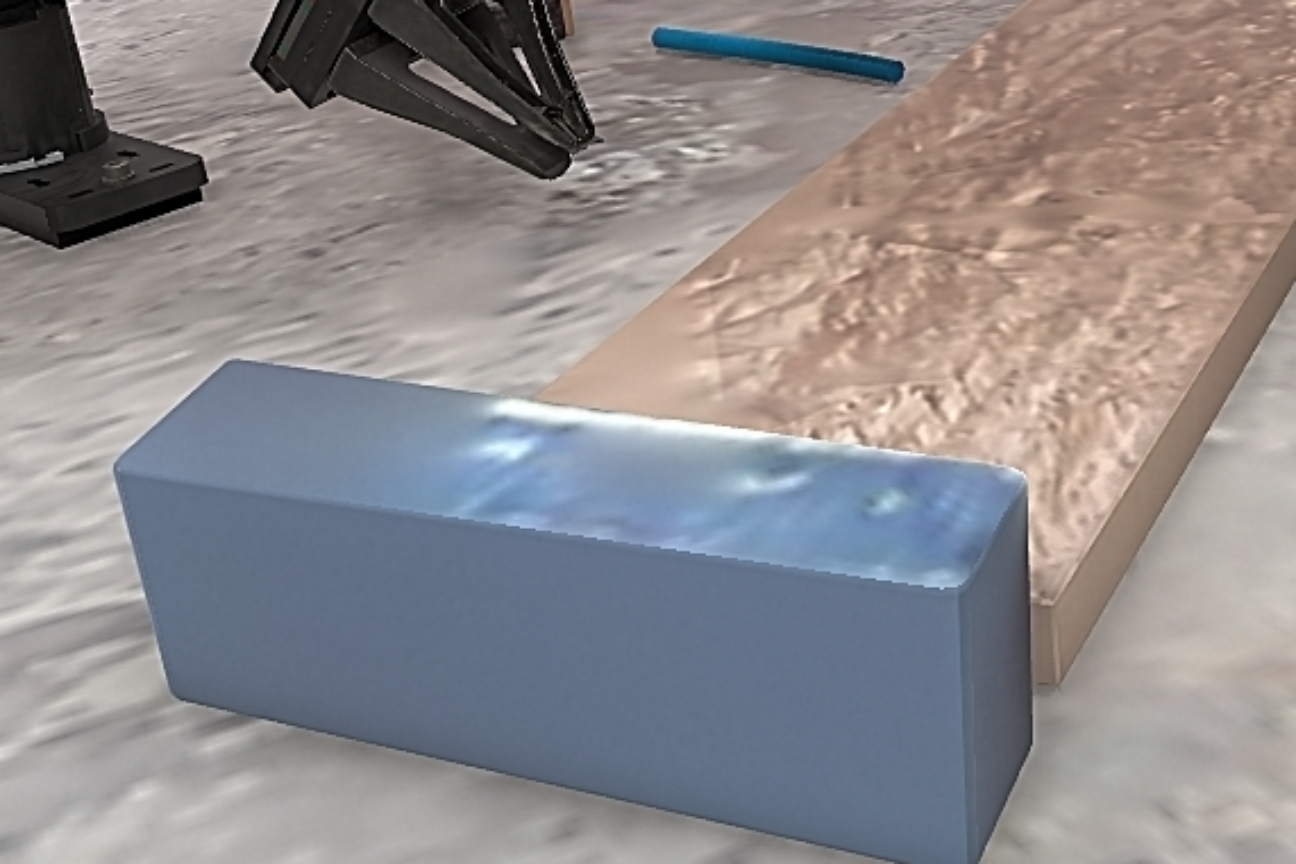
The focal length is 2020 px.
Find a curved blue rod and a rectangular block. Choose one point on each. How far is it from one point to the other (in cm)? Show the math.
Curved blue rod: at (754, 48), depth ≈ 89.6 cm
Rectangular block: at (627, 611), depth ≈ 37.0 cm
Gap in the image plane ≈ 19.2 cm
Depth gap = 89.6 - 37.0 = 52.6 cm
Distance = sqrt(gap in the image plane^2 + depth gap^2) = sqrt(19.2^2 + 52.6^2) = 56.0 cm
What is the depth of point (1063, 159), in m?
0.651
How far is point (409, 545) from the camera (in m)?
0.392
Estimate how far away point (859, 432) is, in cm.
48.3
